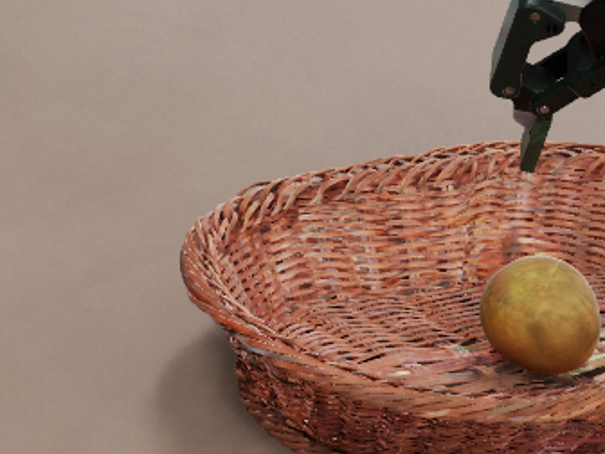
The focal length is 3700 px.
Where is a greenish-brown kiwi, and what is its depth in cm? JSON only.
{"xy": [544, 301], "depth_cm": 178.8}
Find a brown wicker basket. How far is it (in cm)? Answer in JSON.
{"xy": [398, 426], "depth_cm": 169.6}
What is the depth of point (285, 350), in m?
1.69
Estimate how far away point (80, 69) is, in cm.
212.7
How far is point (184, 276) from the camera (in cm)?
176.5
